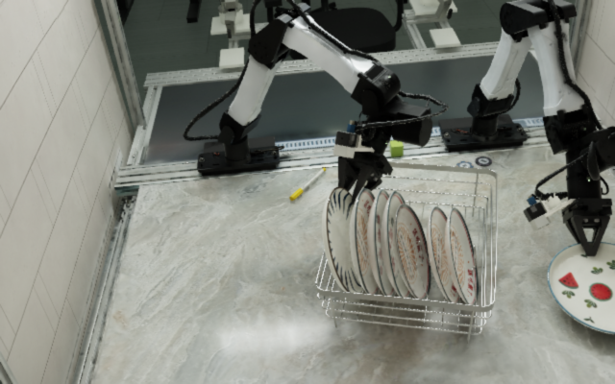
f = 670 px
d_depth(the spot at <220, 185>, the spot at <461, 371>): 0.48 m
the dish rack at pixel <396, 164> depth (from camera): 1.44 m
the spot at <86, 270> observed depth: 1.42 m
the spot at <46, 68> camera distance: 1.32 m
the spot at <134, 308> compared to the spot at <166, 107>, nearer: the spot at <134, 308>
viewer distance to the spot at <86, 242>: 1.44 m
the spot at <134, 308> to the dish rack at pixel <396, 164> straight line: 0.61 m
